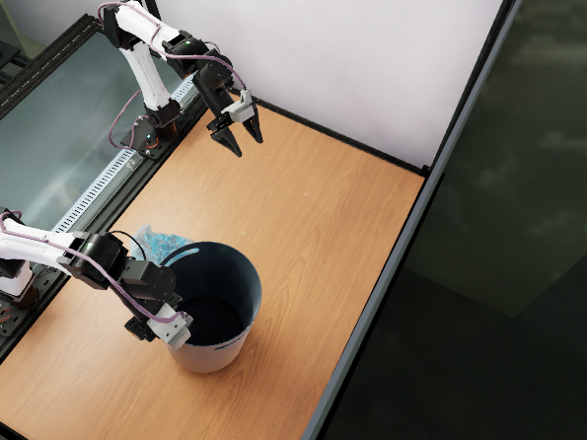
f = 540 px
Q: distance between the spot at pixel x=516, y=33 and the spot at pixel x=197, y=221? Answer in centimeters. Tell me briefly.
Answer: It's about 93 centimeters.
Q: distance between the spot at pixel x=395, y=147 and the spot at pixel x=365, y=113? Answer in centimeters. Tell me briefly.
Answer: It's about 15 centimeters.
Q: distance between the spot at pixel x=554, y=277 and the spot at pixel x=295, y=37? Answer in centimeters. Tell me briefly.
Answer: It's about 120 centimeters.
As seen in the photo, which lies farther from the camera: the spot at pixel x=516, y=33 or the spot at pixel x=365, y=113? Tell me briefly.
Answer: Farther: the spot at pixel x=365, y=113
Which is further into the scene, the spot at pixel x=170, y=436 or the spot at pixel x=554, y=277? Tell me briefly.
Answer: The spot at pixel x=554, y=277 is farther.
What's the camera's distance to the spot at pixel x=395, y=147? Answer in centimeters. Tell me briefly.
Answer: Around 167 centimeters.
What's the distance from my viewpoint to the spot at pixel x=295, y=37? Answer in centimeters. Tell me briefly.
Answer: Roughly 151 centimeters from the viewpoint.
